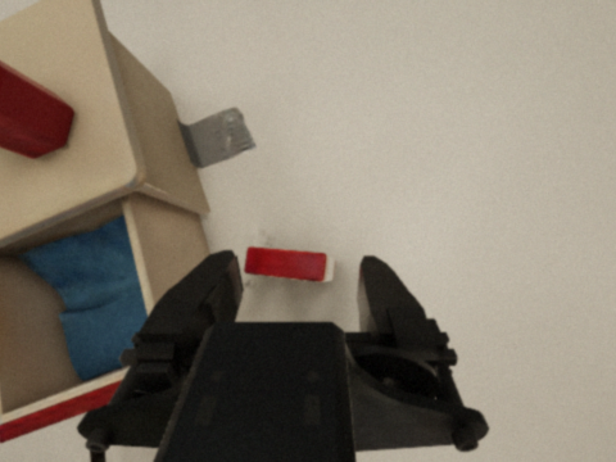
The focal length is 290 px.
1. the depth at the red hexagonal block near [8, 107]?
0.150 m
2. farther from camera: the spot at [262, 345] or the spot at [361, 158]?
the spot at [361, 158]
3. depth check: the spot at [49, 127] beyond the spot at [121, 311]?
no
